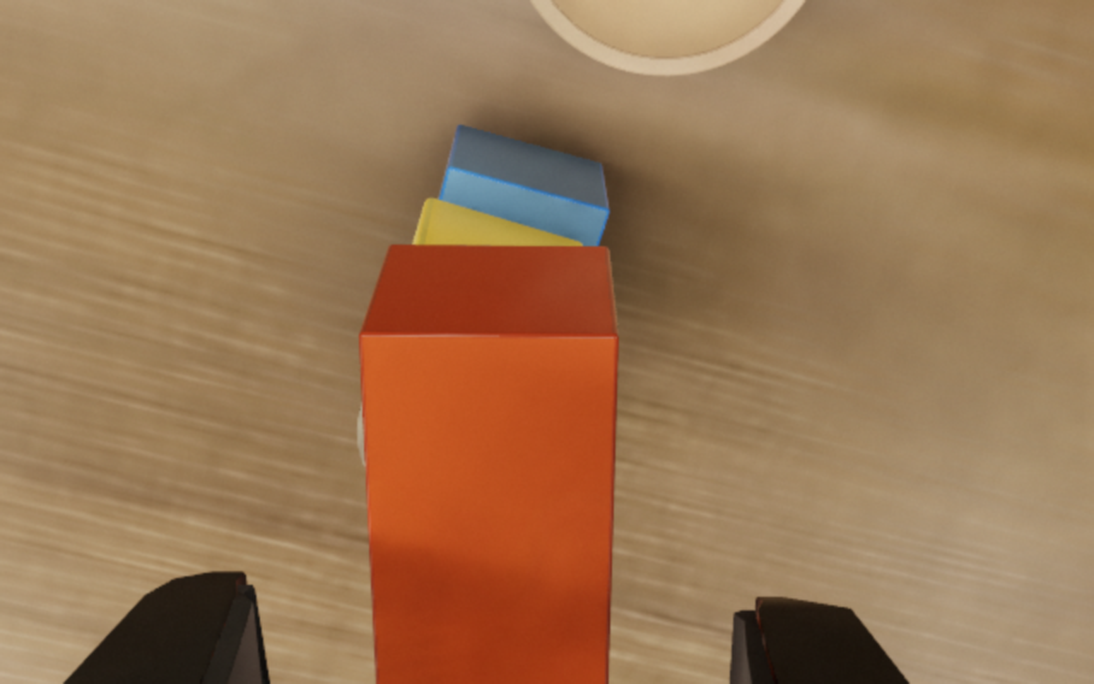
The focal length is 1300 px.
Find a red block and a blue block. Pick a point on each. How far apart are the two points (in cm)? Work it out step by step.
Red block: pixel (510, 342), depth ~ 14.4 cm
Blue block: pixel (505, 182), depth ~ 22.9 cm
Gap across the image ~ 2.8 cm
Depth gap = 22.9 - 14.4 = 8.5 cm
Total distance = sqrt(gap across the image**2 + depth gap**2) = sqrt(2.8**2 + 8.5**2) = 8.9 cm
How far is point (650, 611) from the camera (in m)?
0.302
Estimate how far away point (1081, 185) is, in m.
0.261
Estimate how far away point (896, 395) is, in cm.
28.0
